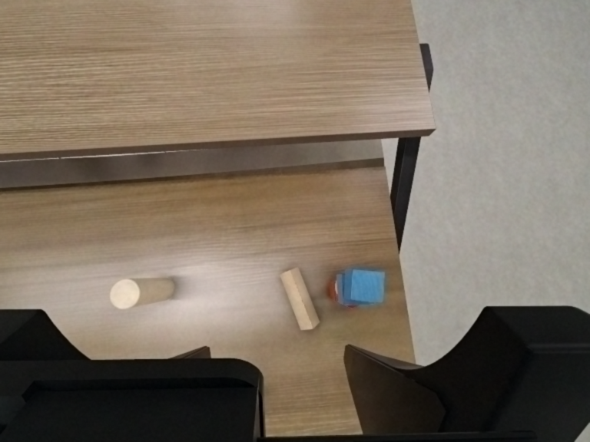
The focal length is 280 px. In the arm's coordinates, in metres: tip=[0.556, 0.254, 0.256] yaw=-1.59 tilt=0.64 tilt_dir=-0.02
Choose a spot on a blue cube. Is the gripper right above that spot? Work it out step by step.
Blue cube: pixel (366, 279)
Spot straight below the gripper: (279, 308)
Error right in the picture: about 0.077 m
Error up in the picture: about 0.037 m
Picture right, in the arm's axes = (cos(yaw), sin(yaw)) = (cos(-1.59), sin(-1.59)) = (-0.019, -1.000)
Picture up, in the arm's axes = (-sin(yaw), cos(yaw)) = (1.000, -0.019)
Move = error right * picture right + error up * picture up = 0.077 * (-0.019, -1.000) + 0.037 * (1.000, -0.019) = (0.036, -0.078) m
Goal = tip + move = (0.556, 0.254) + (0.036, -0.078) = (0.592, 0.176) m
Distance to move = sqrt(0.036^2 + (-0.078)^2) = 0.086 m
Lined up (within 0.02 m)? 0.086 >= 0.02, so no
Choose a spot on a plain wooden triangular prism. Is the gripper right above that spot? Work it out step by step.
Plain wooden triangular prism: pixel (290, 285)
Spot straight below the gripper: (279, 308)
Error right in the picture: about 0.013 m
Error up in the picture: about 0.029 m
Picture right, in the arm's axes = (cos(yaw), sin(yaw)) = (cos(-1.59), sin(-1.59)) = (-0.019, -1.000)
Picture up, in the arm's axes = (-sin(yaw), cos(yaw)) = (1.000, -0.019)
Move = error right * picture right + error up * picture up = 0.013 * (-0.019, -1.000) + 0.029 * (1.000, -0.019) = (0.029, -0.014) m
Goal = tip + move = (0.556, 0.254) + (0.029, -0.014) = (0.585, 0.240) m
Distance to move = sqrt(0.029^2 + (-0.014)^2) = 0.032 m
Lined up (within 0.02 m)? 0.032 >= 0.02, so no
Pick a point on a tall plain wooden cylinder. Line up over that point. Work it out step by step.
Tall plain wooden cylinder: pixel (136, 289)
Spot straight below the gripper: (279, 308)
Error right in the picture: about -0.140 m
Error up in the picture: about 0.027 m
Picture right, in the arm's axes = (cos(yaw), sin(yaw)) = (cos(-1.59), sin(-1.59)) = (-0.019, -1.000)
Picture up, in the arm's axes = (-sin(yaw), cos(yaw)) = (1.000, -0.019)
Move = error right * picture right + error up * picture up = -0.140 * (-0.019, -1.000) + 0.027 * (1.000, -0.019) = (0.030, 0.139) m
Goal = tip + move = (0.556, 0.254) + (0.030, 0.139) = (0.586, 0.393) m
Distance to move = sqrt(0.030^2 + 0.139^2) = 0.142 m
Lined up before moving (within 0.02 m)? 0.142 >= 0.02, so no
